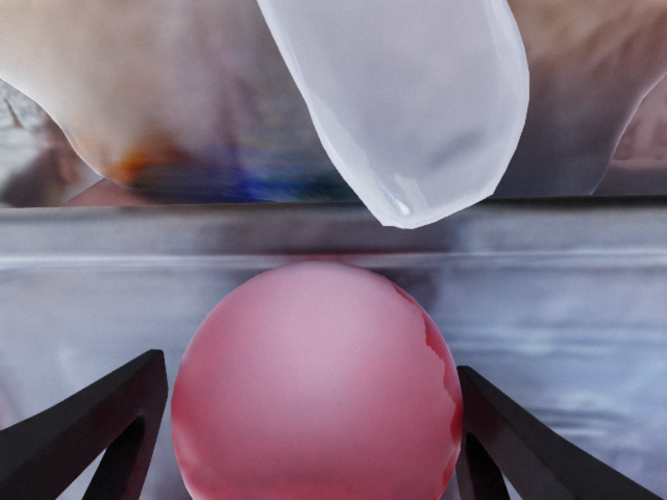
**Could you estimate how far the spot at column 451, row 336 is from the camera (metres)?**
0.126 metres.

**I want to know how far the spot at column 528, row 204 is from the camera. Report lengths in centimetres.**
8.7 centimetres.

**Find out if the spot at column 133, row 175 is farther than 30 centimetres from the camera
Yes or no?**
No.

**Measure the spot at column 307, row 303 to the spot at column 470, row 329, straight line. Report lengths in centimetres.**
5.9 centimetres.

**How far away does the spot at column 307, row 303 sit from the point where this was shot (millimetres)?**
83 millimetres.

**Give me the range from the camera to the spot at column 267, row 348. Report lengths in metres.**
0.078 metres.

